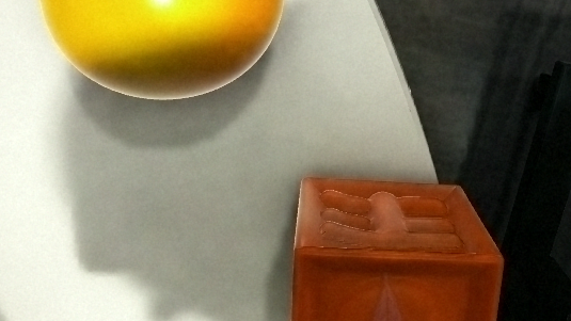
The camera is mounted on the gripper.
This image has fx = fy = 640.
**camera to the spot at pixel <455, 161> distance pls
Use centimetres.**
97.3 centimetres

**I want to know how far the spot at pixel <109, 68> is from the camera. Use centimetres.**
15.6 centimetres

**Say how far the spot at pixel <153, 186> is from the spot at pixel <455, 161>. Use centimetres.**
81.5 centimetres

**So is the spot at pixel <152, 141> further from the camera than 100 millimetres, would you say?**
yes

